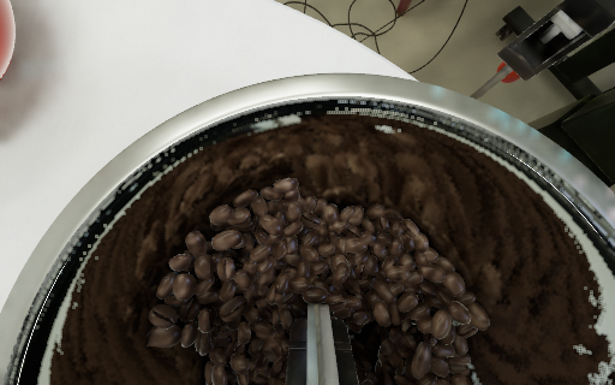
> dist the spot at pixel column 166, row 217 to the single bean near column 455, row 313 in centimeters?
13 centimeters
> how far apart the spot at pixel column 526, row 232 and the spot at pixel column 396, row 119
Report lengths in centimeters.
6 centimeters
> What's the z-distance of the single bean near column 455, row 313 from the camera in centimeters?
11 centimeters
> Which lies at a shorter distance from the camera: the spot at pixel column 526, row 232 or the spot at pixel column 37, row 208?
The spot at pixel column 526, row 232
> Tell me the distance from the viewpoint to the spot at pixel column 396, row 119. Report lengths in centimeters.
7 centimeters
> If you stretched a string from the spot at pixel column 16, row 353 straight to the spot at pixel column 525, row 82, how long would it be in centimeters?
135 centimeters
> Which is farther from the spot the photo was taken from, the spot at pixel column 525, row 82 or the spot at pixel column 347, row 165?
The spot at pixel column 525, row 82
